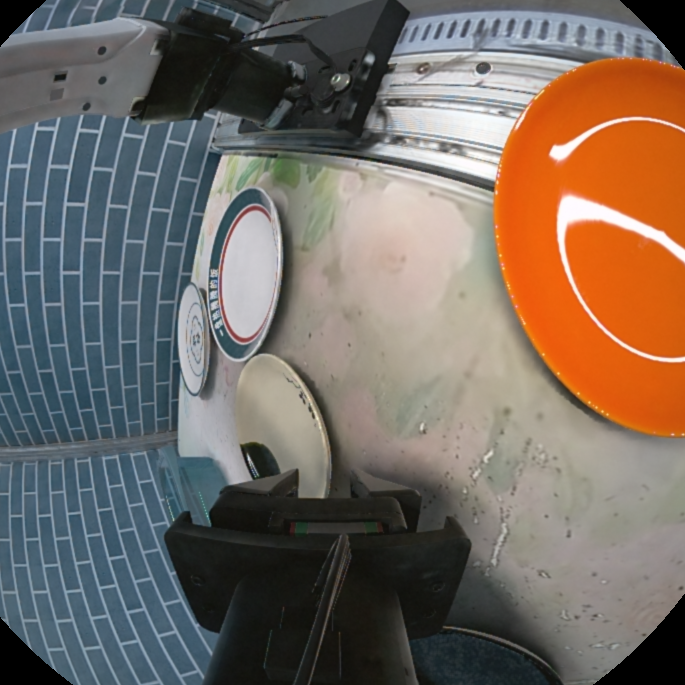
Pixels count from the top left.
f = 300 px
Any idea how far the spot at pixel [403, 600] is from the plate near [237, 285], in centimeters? Estimated: 31.4 centimeters.
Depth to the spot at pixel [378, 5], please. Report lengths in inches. The depth is 4.8 inches.
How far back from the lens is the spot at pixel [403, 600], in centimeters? Roughly 7.9 centimeters.
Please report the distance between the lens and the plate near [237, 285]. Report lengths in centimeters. It's 31.5 centimeters away.
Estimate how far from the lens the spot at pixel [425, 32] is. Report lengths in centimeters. Approximately 12.6 centimeters.
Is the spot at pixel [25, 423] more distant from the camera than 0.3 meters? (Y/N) Y
